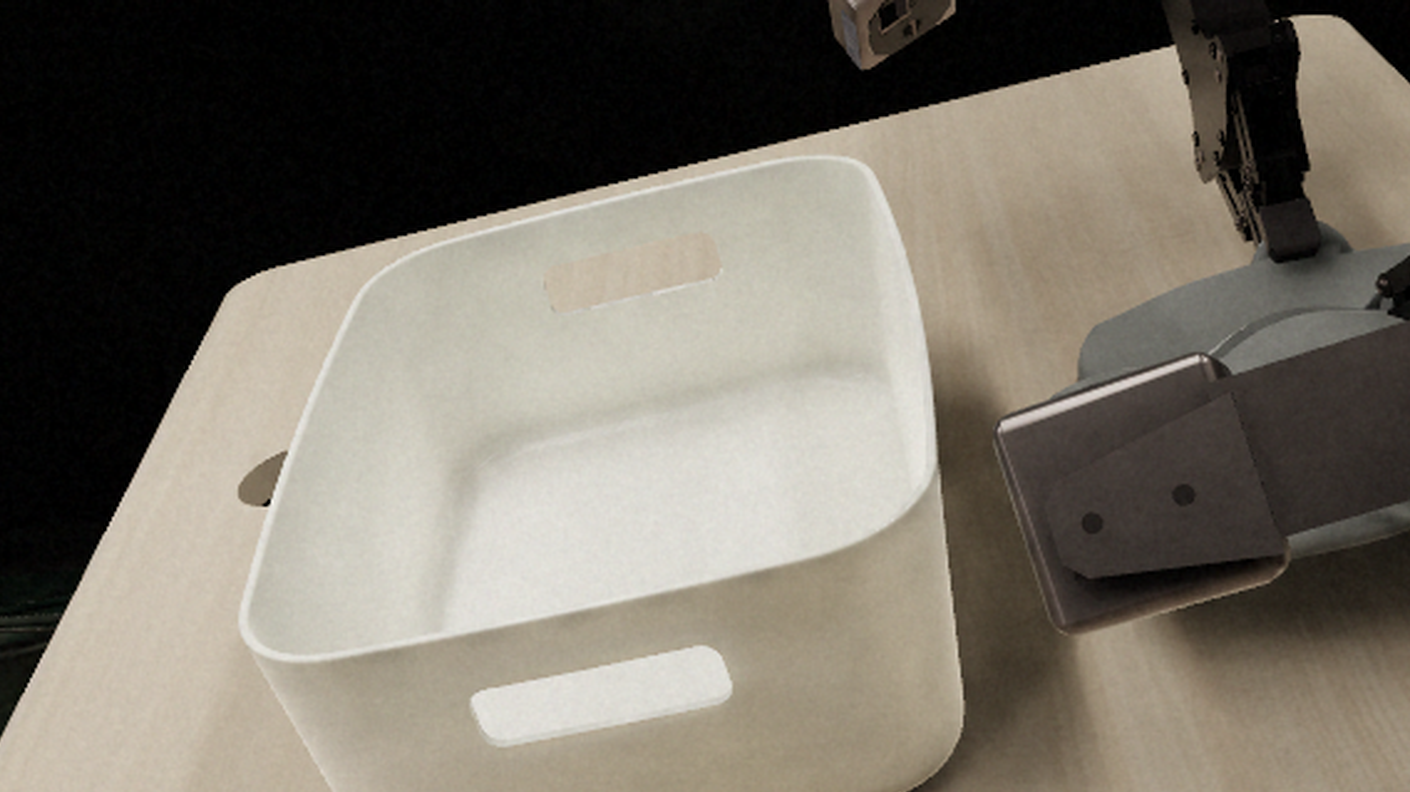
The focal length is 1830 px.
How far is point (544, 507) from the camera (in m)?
0.708
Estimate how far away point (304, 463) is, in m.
0.597
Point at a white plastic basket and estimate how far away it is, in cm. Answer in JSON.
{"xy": [438, 525], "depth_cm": 70.2}
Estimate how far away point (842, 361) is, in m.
0.727
